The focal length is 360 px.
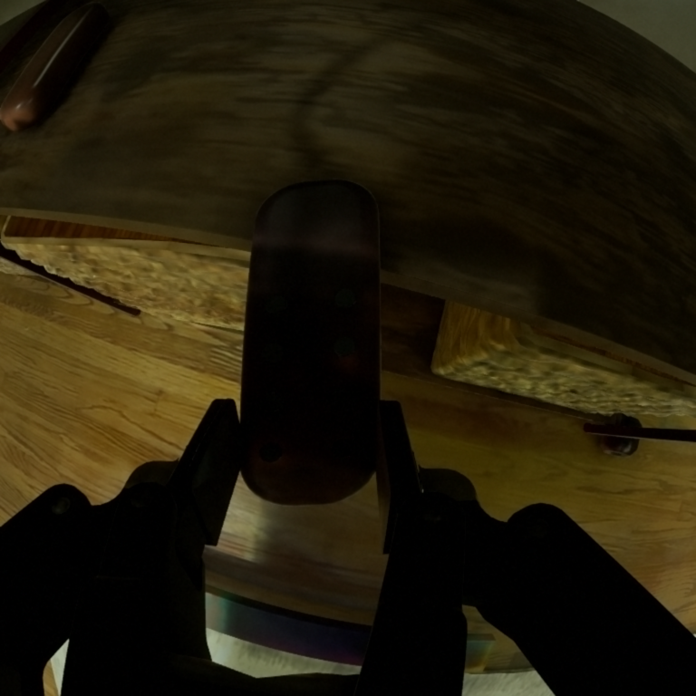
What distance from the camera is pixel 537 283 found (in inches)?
5.12

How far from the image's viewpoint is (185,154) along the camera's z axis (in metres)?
0.14

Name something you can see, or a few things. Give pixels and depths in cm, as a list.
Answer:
- remote [323,308]: 10.7 cm
- glasses case [33,89]: 12.8 cm

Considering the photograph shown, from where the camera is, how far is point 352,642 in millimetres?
427

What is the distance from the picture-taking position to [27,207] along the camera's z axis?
0.14 m

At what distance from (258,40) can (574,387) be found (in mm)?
364

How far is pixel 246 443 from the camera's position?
10.1cm

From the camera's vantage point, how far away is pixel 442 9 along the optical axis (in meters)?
0.16

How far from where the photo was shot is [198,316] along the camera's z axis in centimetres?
43.3

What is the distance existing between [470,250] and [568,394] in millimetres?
329

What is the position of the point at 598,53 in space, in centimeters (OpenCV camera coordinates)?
(18.3, -21.5, 15.4)

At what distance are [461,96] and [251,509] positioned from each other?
1.985 feet

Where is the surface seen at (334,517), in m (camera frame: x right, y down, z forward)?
(-0.021, 0.275, 0.543)

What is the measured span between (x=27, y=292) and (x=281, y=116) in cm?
88.4

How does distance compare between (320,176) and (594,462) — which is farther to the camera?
(594,462)

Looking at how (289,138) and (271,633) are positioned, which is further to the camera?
(271,633)

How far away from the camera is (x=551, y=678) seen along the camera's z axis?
39mm

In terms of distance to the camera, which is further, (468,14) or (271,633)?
(271,633)
